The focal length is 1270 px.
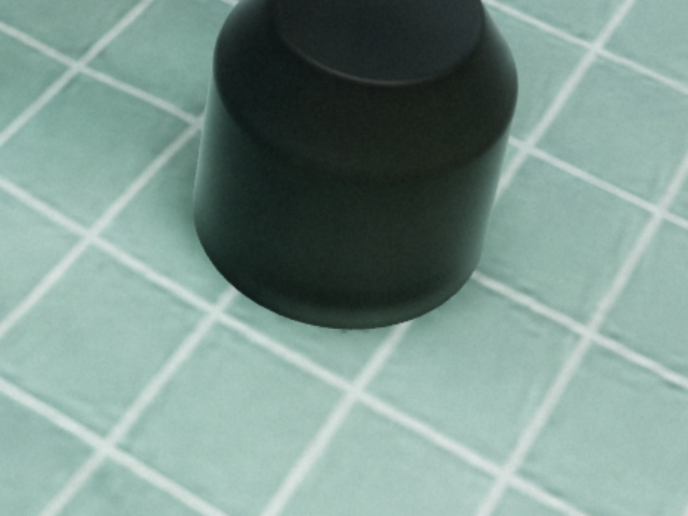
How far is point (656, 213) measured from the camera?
34.2 cm

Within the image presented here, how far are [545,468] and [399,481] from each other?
3.4 cm

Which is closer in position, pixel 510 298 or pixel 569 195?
pixel 510 298

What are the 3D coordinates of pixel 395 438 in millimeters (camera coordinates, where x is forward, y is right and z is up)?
(290, 12, -41)

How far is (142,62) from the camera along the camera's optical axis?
0.355 metres

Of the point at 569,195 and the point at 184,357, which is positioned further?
the point at 569,195

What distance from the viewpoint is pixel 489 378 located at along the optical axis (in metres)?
0.303

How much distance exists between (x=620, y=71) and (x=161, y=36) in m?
0.132

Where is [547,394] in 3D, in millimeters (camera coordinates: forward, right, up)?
(303, 48, -32)

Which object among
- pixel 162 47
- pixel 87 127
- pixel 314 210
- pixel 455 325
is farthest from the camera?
pixel 162 47

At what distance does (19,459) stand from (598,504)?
0.129 m

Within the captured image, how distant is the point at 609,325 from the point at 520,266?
0.086 ft

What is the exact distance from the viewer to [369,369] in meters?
0.301

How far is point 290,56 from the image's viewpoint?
0.878 ft

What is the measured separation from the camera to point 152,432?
0.928 feet

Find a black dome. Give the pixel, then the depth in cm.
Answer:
[329, 165], 26.9 cm

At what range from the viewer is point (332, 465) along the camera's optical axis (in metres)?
0.283

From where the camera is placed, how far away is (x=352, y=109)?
265 millimetres
